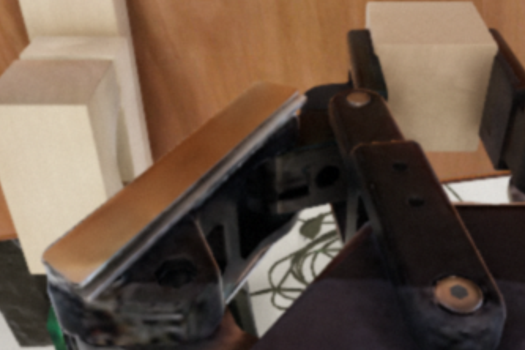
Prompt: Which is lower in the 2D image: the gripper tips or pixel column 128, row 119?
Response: pixel column 128, row 119

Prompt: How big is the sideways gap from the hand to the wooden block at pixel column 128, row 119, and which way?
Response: 8.9 cm to the left

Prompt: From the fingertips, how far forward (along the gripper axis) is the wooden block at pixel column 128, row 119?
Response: 1.6 cm

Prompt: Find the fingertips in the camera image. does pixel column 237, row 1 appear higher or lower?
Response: higher

